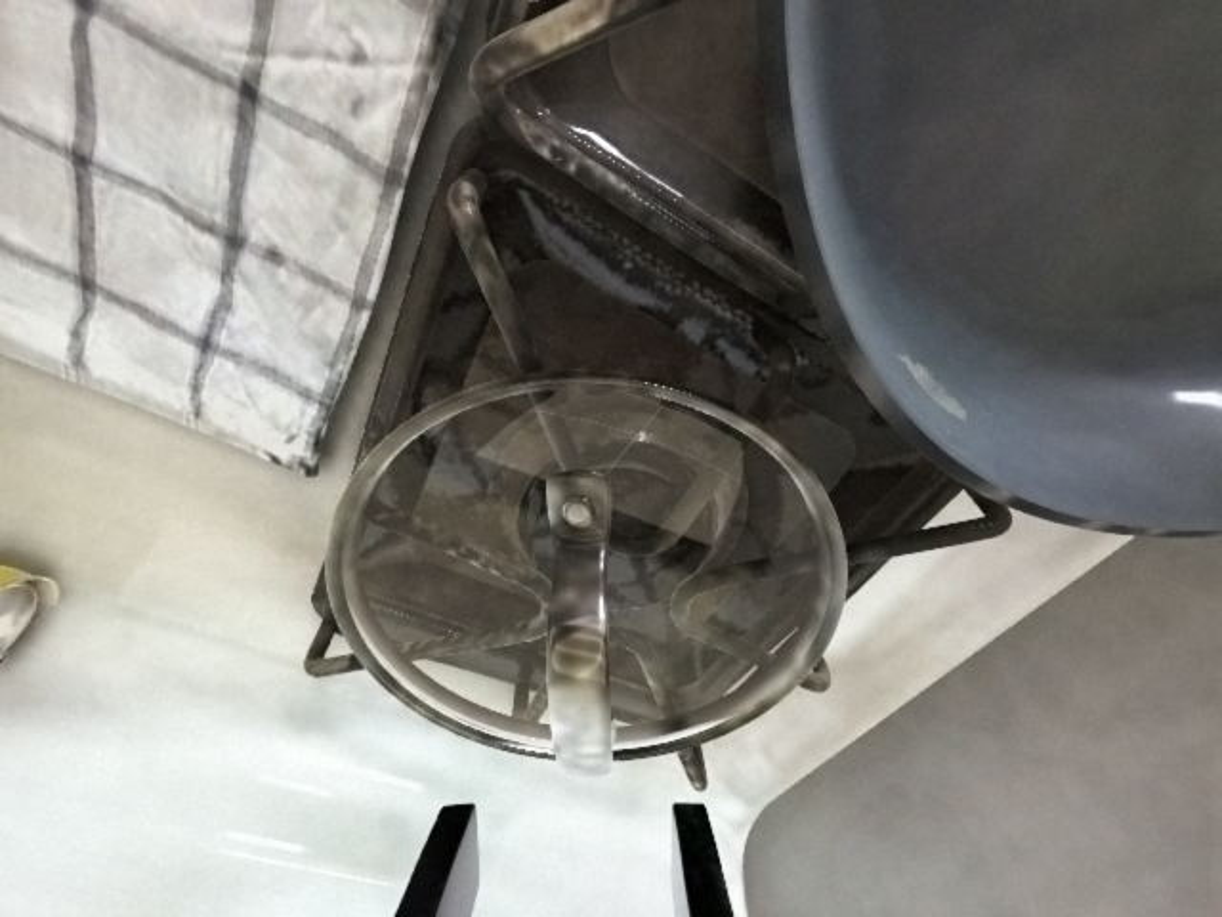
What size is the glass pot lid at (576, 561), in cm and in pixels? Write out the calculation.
Physical span ≈ 16.5 cm
Edge pixels: (351, 475), (822, 656)
Span in pixels = √((822 − 351)² + (656 − 475)²) = 505 px
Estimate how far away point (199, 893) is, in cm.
18.0
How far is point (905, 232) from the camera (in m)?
0.101
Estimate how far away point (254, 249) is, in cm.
13.3
